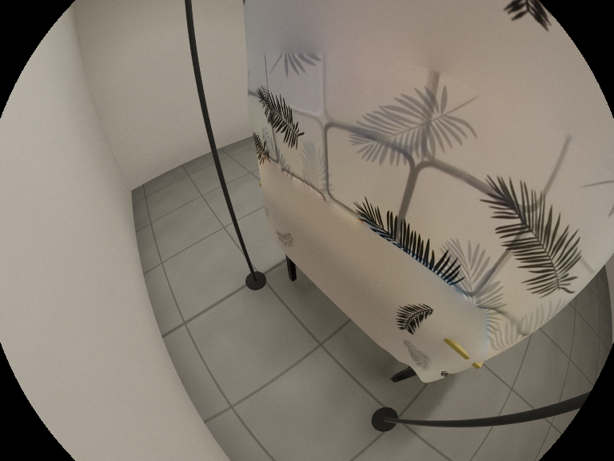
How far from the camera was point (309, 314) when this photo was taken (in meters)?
1.264

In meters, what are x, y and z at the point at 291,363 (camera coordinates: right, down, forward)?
(-0.083, 0.710, 1.055)

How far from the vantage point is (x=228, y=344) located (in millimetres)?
1122

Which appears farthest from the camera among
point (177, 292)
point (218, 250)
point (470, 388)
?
point (218, 250)

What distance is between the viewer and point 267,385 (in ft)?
3.174

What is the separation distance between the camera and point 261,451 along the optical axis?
0.703 meters

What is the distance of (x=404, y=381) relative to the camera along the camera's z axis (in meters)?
0.942

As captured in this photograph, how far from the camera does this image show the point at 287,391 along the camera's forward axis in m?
0.945

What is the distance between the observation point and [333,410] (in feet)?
2.841

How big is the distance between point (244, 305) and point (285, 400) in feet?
2.054

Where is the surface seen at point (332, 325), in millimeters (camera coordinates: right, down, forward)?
(145, 544, 1210)

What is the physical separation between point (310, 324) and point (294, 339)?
0.130 meters

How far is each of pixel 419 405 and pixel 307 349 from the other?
0.711m

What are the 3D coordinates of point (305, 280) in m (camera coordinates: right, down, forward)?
(-0.013, 0.323, 1.429)

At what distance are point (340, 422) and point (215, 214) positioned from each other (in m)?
1.821

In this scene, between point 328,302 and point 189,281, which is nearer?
point 328,302

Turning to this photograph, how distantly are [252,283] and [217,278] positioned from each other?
268 mm

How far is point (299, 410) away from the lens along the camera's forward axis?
87.4 cm

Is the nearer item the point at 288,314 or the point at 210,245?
the point at 288,314

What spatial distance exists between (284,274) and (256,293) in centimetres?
22.7

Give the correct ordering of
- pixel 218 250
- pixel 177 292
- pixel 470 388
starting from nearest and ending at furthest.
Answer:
pixel 470 388
pixel 177 292
pixel 218 250

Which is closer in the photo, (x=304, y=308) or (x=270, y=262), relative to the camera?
(x=304, y=308)

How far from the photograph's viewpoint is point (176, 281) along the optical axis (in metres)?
1.412
